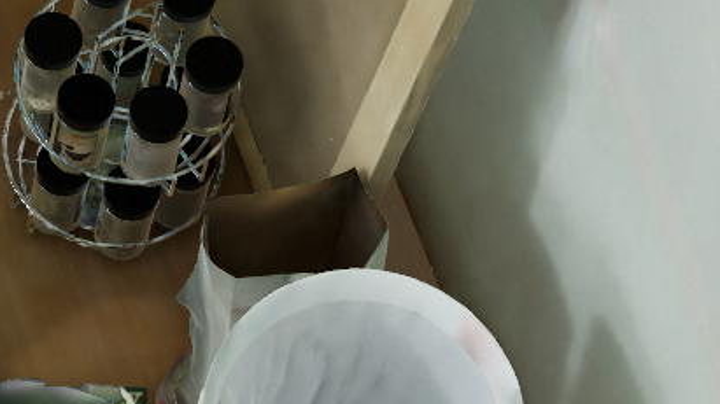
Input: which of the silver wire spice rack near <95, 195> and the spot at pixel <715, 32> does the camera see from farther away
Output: The silver wire spice rack near <95, 195>.
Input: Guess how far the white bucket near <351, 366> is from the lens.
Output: 13.1 feet.
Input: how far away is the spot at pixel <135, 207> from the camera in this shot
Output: 13.5 feet.
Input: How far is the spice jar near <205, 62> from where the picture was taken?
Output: 13.2 feet.
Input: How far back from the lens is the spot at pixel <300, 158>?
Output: 13.6 feet.
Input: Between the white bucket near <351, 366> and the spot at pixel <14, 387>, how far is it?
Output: 0.9 feet.
